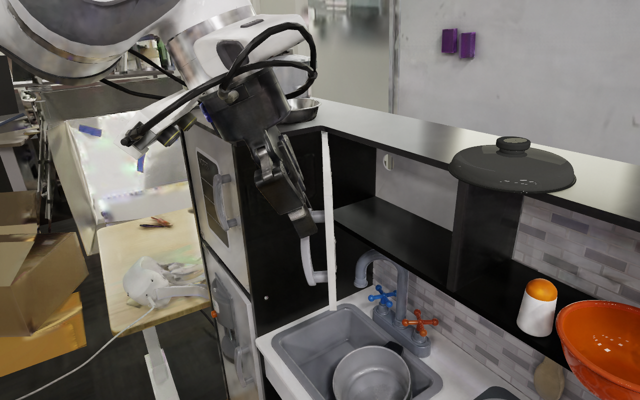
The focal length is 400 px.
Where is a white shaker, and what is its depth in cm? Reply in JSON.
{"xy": [534, 316], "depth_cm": 41.5}
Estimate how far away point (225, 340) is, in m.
0.923
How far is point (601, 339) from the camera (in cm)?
39.3
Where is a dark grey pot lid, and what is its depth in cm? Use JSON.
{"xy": [531, 174], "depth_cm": 36.8}
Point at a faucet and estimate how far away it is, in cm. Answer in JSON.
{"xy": [400, 293], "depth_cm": 68.2}
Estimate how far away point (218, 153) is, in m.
0.667
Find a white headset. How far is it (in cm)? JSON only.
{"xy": [146, 278], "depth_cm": 103.7}
